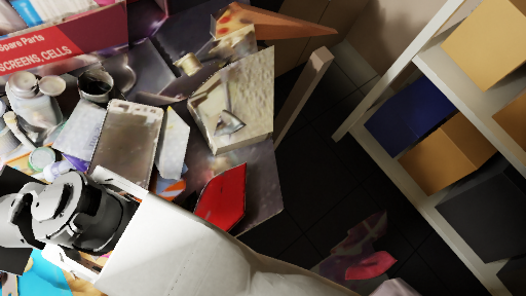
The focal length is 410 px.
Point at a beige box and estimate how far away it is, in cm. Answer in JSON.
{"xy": [231, 88], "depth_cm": 72.3}
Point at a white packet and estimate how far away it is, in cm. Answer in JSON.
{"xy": [72, 141], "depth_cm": 59.1}
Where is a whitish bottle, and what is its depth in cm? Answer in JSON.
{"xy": [29, 113], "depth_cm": 55.5}
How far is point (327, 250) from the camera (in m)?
1.384
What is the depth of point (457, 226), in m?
1.398
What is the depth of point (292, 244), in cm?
136.2
